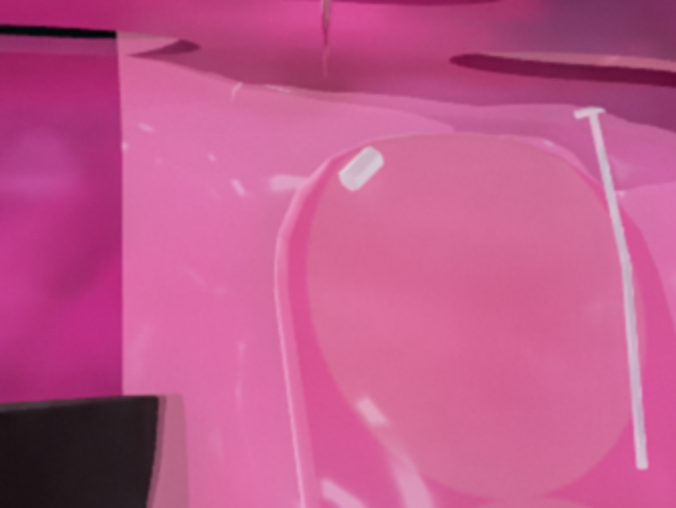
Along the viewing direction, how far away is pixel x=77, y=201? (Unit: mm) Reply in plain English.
The range from the camera to pixel x=77, y=201 is 118 millimetres.
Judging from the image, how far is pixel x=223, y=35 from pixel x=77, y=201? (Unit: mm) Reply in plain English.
The real-world distance between pixel x=223, y=35 and pixel x=77, y=201 is approximately 31 millimetres.
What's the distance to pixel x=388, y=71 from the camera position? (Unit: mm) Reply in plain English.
The image puts pixel x=388, y=71 at a depth of 103 millimetres.
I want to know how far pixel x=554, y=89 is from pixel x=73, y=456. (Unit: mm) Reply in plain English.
The Euclidean distance from pixel x=554, y=89 to pixel x=73, y=456 measures 62 millimetres.
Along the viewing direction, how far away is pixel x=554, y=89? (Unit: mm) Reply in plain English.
The estimated depth of pixel x=554, y=89 from the camera is 106 millimetres.
